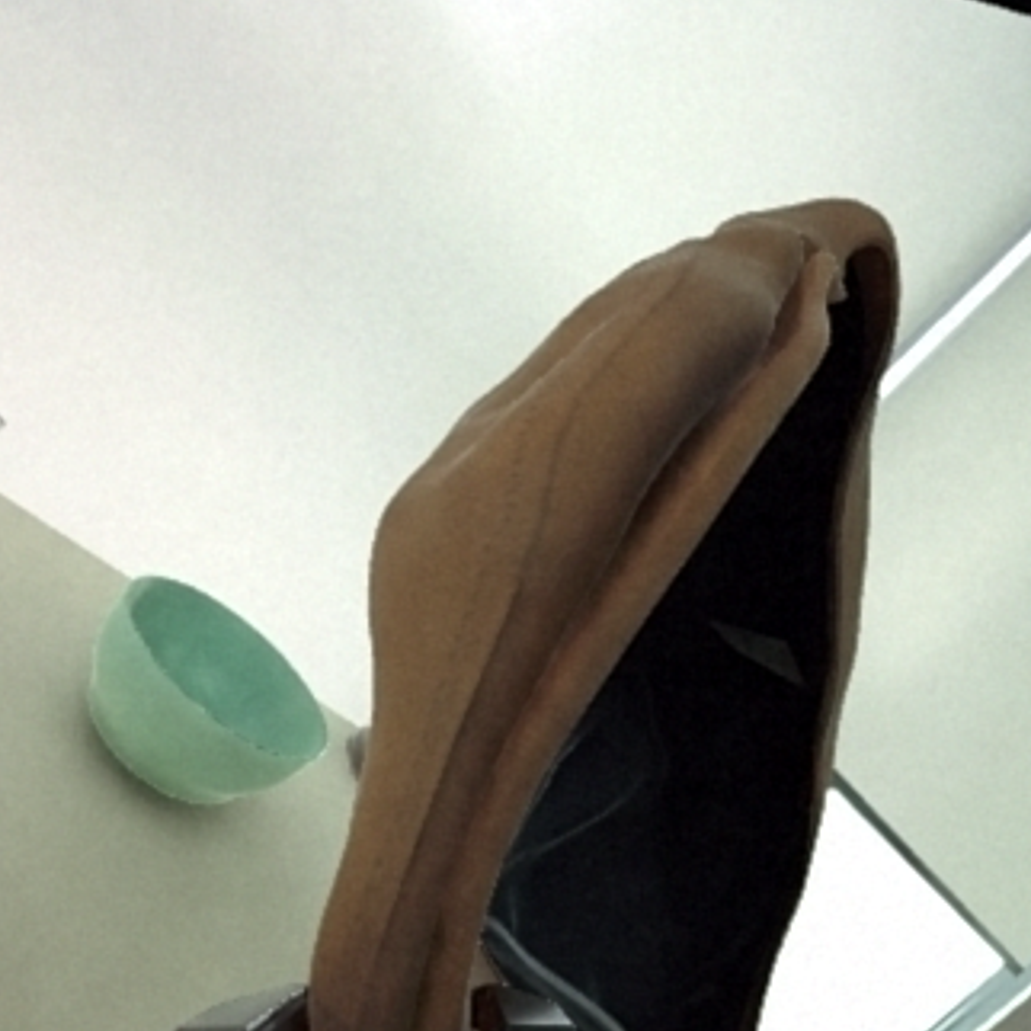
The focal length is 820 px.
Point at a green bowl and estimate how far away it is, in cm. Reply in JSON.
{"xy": [200, 654], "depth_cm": 47.5}
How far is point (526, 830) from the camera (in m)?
0.233
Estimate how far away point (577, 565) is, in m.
0.072
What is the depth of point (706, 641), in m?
0.300
